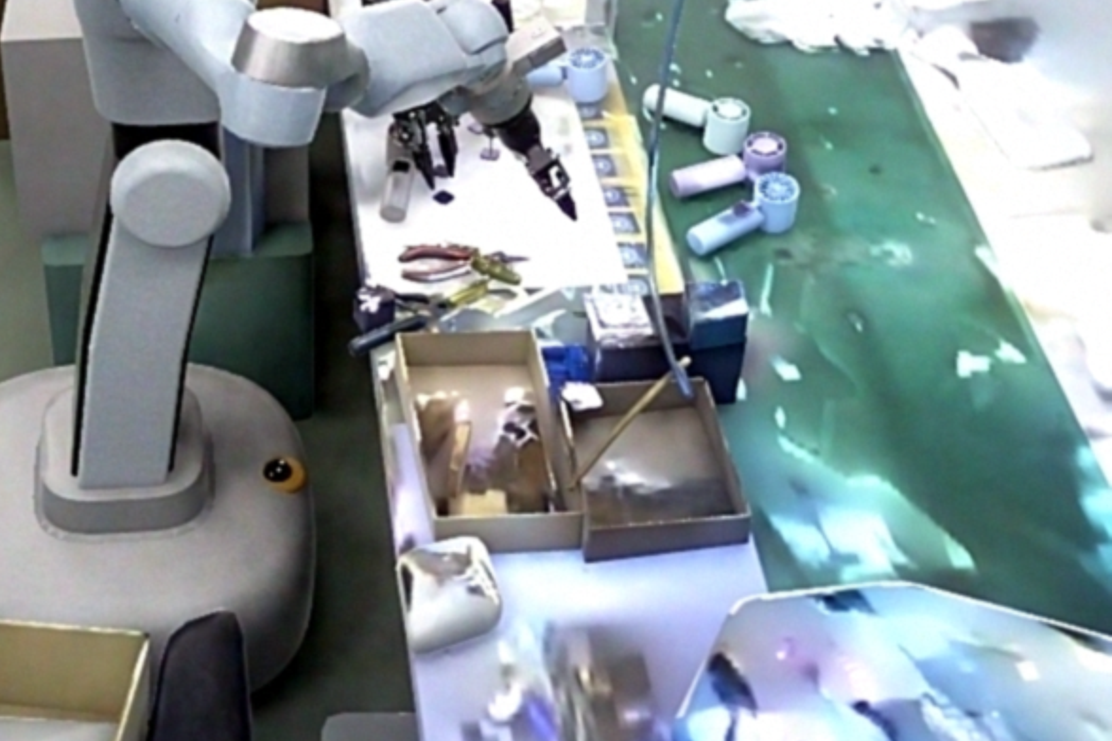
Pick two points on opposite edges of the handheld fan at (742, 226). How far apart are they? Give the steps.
Real size ≈ 15.4 cm
Endpoints: (704, 255), (798, 185)
Apparent size = √((798 - 704)² + (255 - 185)²) = 117 px
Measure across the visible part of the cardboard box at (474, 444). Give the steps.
Real size ≈ 16.6 cm
Endpoints: (414, 458), (559, 425)
Apparent size = √((559 - 414)² + (458 - 425)²) = 149 px
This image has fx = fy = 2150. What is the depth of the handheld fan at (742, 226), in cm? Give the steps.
Depth = focal length × real size / apparent size = 2150 × 15.4 / 117 = 283.0 cm
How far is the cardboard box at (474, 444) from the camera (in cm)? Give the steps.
Depth = focal length × real size / apparent size = 2150 × 16.6 / 149 = 239.5 cm
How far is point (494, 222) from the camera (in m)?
2.710
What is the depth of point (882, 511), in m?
2.339
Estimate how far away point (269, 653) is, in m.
2.960
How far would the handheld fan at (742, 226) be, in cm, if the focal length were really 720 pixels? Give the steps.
Depth = focal length × real size / apparent size = 720 × 15.4 / 117 = 94.8 cm
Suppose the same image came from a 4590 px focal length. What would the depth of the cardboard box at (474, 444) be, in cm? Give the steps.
Depth = focal length × real size / apparent size = 4590 × 16.6 / 149 = 511.4 cm
